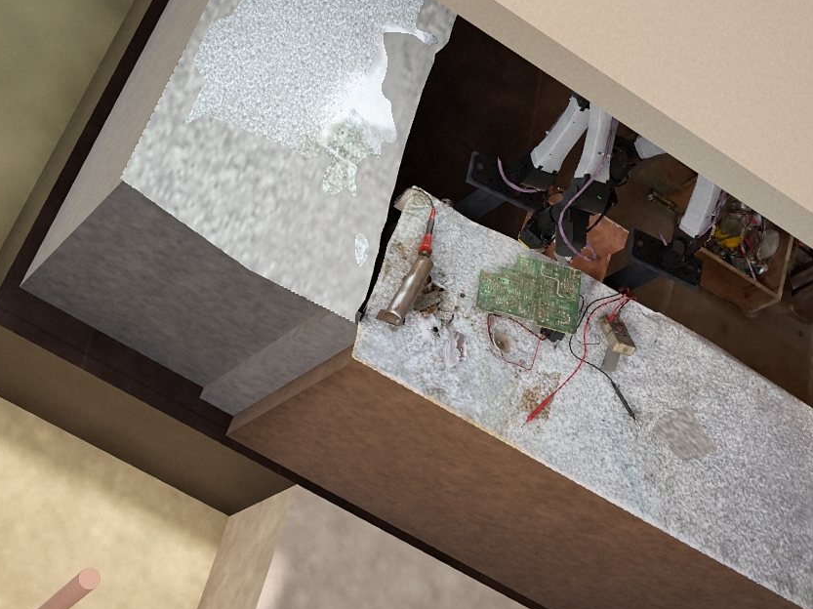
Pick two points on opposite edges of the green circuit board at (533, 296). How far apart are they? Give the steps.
True size: about 23.7 cm
Edge pixels: (479, 281), (578, 310)
Size in the image = sqrt((578 - 479)^2 + (310 - 281)^2) = 103 px
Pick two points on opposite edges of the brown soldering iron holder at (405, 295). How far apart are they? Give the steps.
True size: about 16.9 cm
Edge pixels: (388, 322), (430, 259)
Size in the image = sqrt((430 - 388)^2 + (322 - 259)^2) = 76 px
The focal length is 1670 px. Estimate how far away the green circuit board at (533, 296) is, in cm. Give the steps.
Distance from the camera = focal length * true size / size in the image = 1670 * 23.7 / 103 = 384.3 cm
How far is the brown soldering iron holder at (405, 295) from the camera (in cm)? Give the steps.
Distance from the camera = focal length * true size / size in the image = 1670 * 16.9 / 76 = 371.4 cm
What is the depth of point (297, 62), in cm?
372.2
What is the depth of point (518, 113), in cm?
498.0
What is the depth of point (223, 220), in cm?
348.6
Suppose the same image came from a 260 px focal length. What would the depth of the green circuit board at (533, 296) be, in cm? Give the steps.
Distance from the camera = focal length * true size / size in the image = 260 * 23.7 / 103 = 59.8 cm
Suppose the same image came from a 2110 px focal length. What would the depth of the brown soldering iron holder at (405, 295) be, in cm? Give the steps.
Distance from the camera = focal length * true size / size in the image = 2110 * 16.9 / 76 = 469.2 cm
